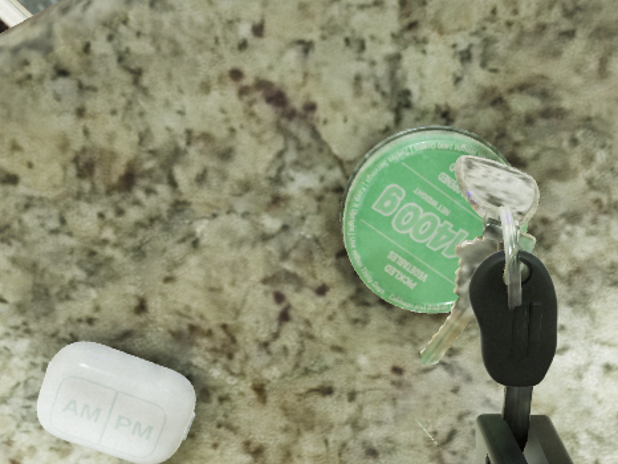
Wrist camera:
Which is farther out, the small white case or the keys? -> the small white case
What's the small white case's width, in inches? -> 2.3 inches
